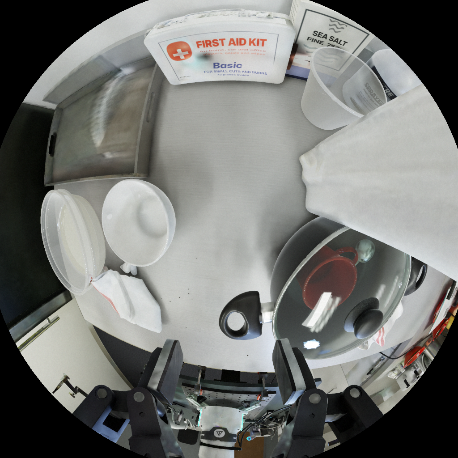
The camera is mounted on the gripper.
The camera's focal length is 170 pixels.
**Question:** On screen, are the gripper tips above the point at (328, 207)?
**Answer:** no

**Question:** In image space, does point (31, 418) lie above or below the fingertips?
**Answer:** below

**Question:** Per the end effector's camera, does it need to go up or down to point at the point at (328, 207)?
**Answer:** up

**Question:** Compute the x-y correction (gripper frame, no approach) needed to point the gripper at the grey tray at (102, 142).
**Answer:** 27.6 cm to the left; 22.8 cm up

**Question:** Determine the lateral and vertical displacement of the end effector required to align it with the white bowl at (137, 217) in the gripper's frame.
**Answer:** 17.0 cm to the left; 5.9 cm up

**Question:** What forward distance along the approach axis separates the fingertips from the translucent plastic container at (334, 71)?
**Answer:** approx. 10.6 cm

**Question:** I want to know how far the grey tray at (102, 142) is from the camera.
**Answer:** approx. 25.6 cm

